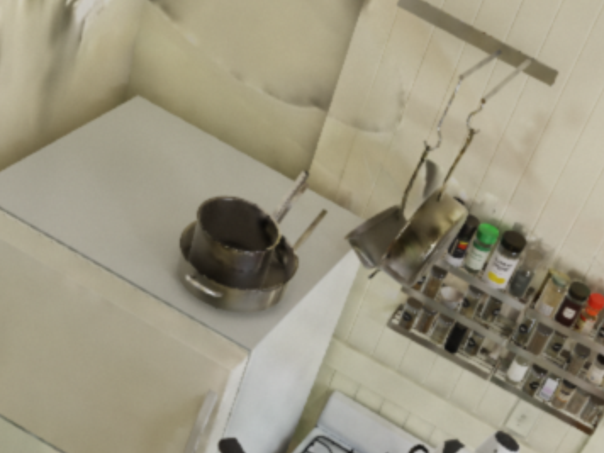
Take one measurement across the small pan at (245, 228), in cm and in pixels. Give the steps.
Actual size ≈ 18.1 cm
Opposite edges: (203, 201), (281, 235)
Size in the image = √((281 - 203)² + (235 - 201)²) = 85 px
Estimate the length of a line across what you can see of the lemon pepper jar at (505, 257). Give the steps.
Actual size ≈ 15.3 cm
Opposite edges: (491, 286), (518, 232)
Size in the image = √((518 - 491)² + (286 - 232)²) = 60 px
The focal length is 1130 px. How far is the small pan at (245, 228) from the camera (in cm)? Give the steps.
Depth = focal length · actual size / size in the image = 1130 · 18.1 / 85 = 240.6 cm
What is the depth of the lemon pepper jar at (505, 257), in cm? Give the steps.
Depth = focal length · actual size / size in the image = 1130 · 15.3 / 60 = 288.1 cm
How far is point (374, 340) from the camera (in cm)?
318.9
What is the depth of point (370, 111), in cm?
281.2
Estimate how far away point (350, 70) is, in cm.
277.3
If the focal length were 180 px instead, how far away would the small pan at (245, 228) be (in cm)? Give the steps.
Depth = focal length · actual size / size in the image = 180 · 18.1 / 85 = 38.3 cm
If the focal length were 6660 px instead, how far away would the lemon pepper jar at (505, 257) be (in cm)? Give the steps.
Depth = focal length · actual size / size in the image = 6660 · 15.3 / 60 = 1698.3 cm
